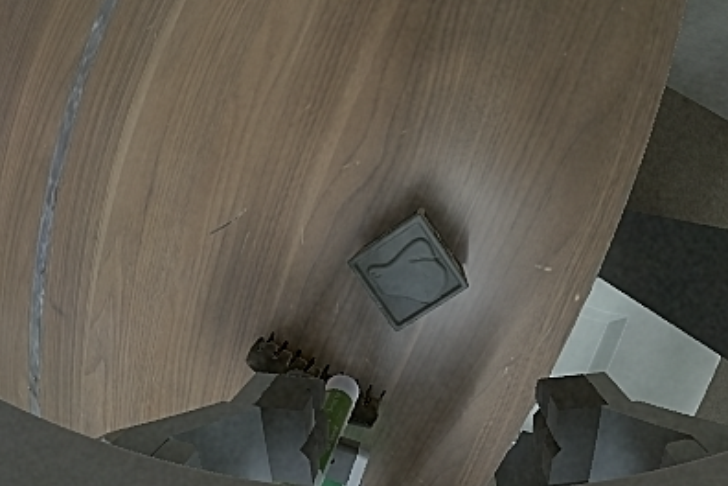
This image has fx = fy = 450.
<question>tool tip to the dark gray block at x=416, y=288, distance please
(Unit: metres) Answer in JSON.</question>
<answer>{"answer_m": 0.174}</answer>
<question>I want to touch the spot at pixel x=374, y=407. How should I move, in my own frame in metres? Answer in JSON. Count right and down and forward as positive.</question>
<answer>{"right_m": -0.040, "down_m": 0.115, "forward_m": 0.200}</answer>
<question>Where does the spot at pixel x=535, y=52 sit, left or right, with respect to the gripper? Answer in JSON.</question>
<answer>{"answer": "right"}</answer>
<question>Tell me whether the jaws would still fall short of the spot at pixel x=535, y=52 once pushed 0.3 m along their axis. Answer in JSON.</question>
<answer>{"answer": false}</answer>
